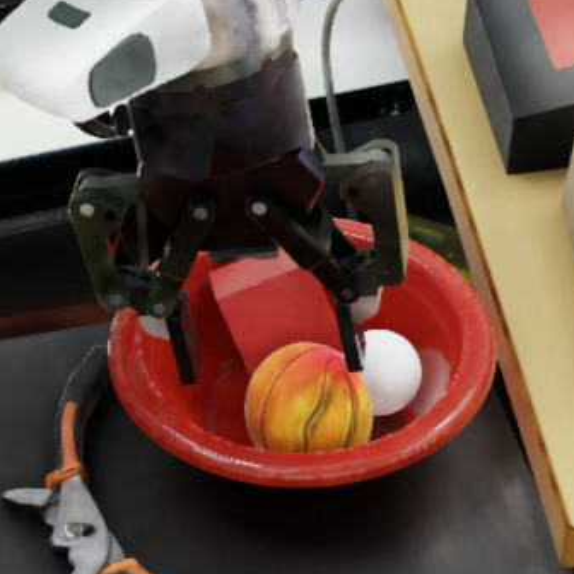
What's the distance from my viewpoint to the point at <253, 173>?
The depth of the point at <253, 173> is 1084 mm.

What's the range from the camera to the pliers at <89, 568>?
The range from the camera to the pliers at <89, 568> is 1128 mm.

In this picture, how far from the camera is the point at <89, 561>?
From the lens, the point at <89, 561> is about 1131 mm away.

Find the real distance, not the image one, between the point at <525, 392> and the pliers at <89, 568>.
From the point at <525, 392> to the pliers at <89, 568> it is 232 mm.

